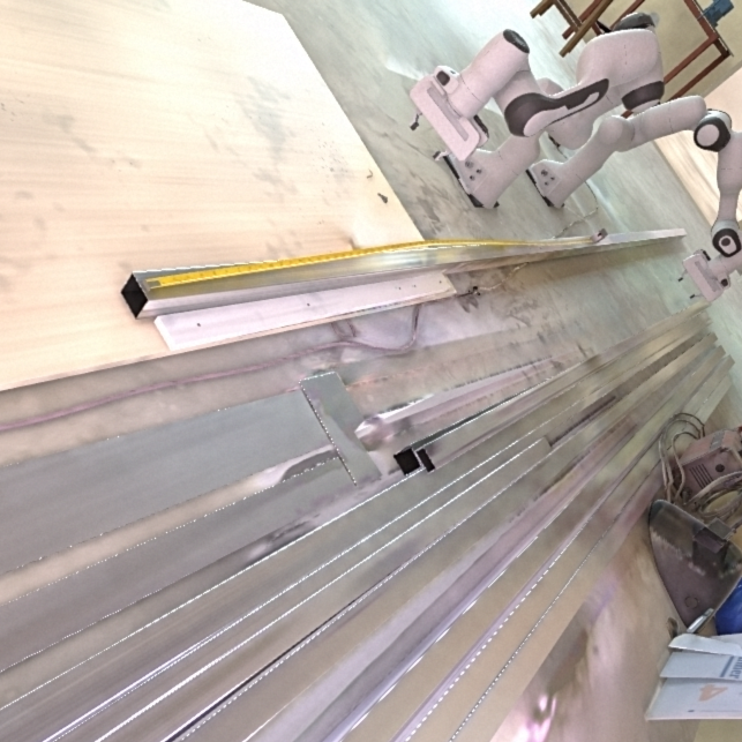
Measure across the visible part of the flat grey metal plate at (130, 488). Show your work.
Physical span ≈ 11.7 cm
Edge pixels: (111, 438), (142, 517)
Apparent span = √((142 − 111)² + (517 − 438)²) = 85 px
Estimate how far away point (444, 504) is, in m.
1.140
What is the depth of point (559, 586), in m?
1.261
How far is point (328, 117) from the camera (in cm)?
158.3
